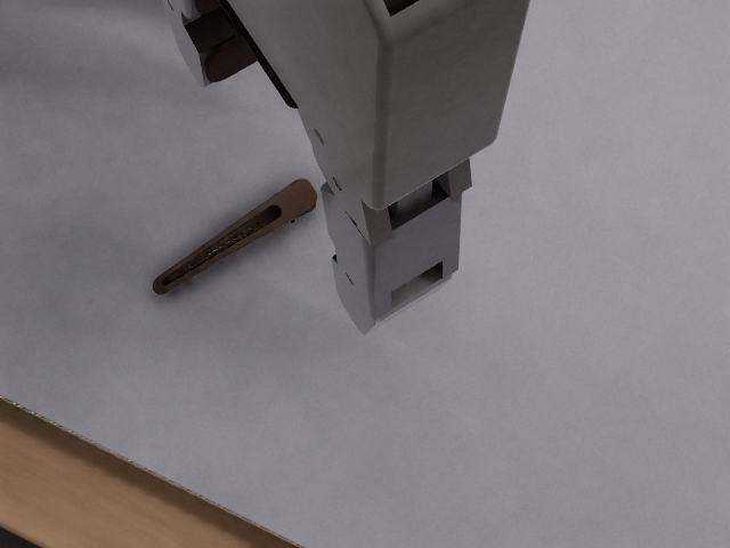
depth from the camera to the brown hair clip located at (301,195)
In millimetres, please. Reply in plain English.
The camera's distance to the brown hair clip located at (301,195) comes out to 657 mm.

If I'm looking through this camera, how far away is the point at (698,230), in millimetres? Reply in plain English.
From the lens, the point at (698,230) is about 684 mm away.

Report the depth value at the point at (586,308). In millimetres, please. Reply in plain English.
Looking through the camera, the point at (586,308) is about 674 mm away.

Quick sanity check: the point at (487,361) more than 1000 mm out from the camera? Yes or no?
no

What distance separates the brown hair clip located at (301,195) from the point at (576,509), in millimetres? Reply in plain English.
The brown hair clip located at (301,195) and the point at (576,509) sit about 176 mm from each other.

